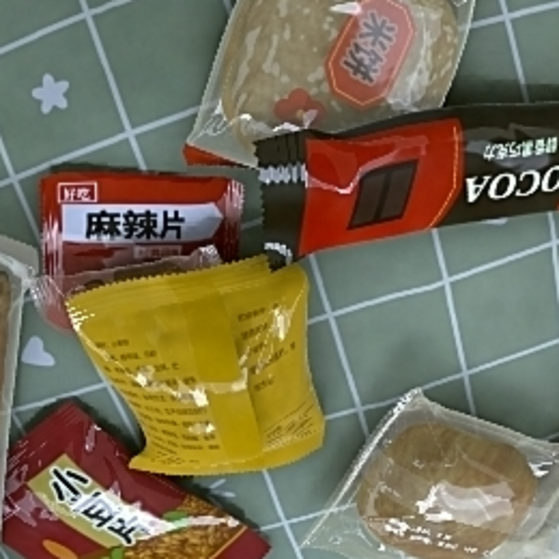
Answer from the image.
- camera-to-dark red snack packet at column 102, row 536 distance: 29 cm
- measured depth of the point at column 168, row 168: 25 cm
- line length the yellow snack packet at column 252, row 375 to the chocolate bar at column 534, row 149: 13 cm
- straight-line distance the wrapped bun at column 413, row 497 to the dark red snack packet at column 102, row 536: 14 cm
- straight-line distance the point at column 297, row 527 to the point at column 239, row 538: 3 cm
